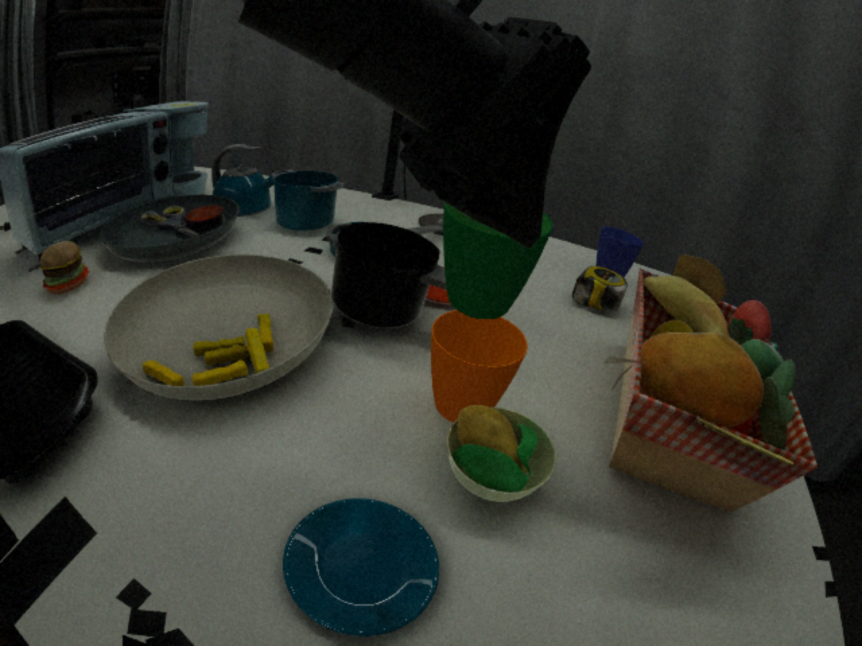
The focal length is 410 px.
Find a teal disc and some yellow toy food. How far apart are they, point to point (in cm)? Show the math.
Teal disc: pixel (369, 565), depth ~ 22.9 cm
Yellow toy food: pixel (500, 459), depth ~ 26.8 cm
Offset in the image plane ~ 10.6 cm
Depth offset = 26.8 - 22.9 = 3.9 cm
Distance = sqrt(offset in the image plane**2 + depth offset**2) = sqrt(10.6**2 + 3.9**2) = 11.3 cm
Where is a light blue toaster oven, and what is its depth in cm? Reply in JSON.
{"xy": [154, 160], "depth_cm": 61.0}
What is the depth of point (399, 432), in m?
0.333
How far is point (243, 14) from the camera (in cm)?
11.2
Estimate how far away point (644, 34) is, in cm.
73.1
